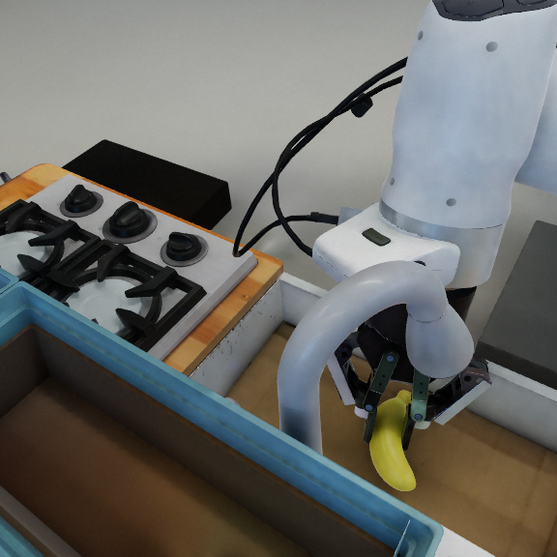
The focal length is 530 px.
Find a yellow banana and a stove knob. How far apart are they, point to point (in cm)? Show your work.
Yellow banana: at (393, 418), depth ≈ 47.0 cm
Stove knob: at (120, 224), depth ≈ 56.2 cm
Offset in the image plane ≈ 32.7 cm
Depth offset = 56.2 - 47.0 = 9.2 cm
Total distance = sqrt(offset in the image plane^2 + depth offset^2) = sqrt(32.7^2 + 9.2^2) = 34.0 cm
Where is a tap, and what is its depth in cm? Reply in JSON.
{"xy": [333, 319], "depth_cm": 22.1}
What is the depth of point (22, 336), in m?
0.31
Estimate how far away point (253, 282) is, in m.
0.53
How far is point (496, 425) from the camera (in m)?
0.50
